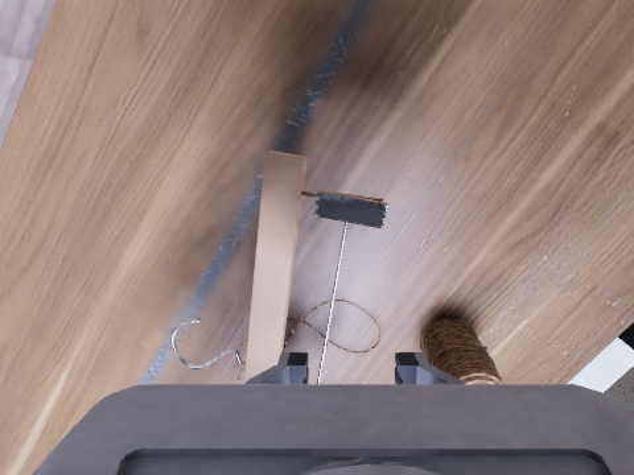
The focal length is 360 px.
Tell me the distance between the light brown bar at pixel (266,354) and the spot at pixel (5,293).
~38.4 centimetres
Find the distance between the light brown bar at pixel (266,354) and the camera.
~29.9 centimetres
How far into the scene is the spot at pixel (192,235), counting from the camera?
~43.1 centimetres
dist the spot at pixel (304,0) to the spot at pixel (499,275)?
~36.4 centimetres
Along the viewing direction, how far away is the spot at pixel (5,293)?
~47.2 centimetres
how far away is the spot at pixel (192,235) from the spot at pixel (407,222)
~25.0 centimetres
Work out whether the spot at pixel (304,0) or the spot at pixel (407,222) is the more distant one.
the spot at pixel (407,222)
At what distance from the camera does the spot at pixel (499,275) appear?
~42.2 centimetres
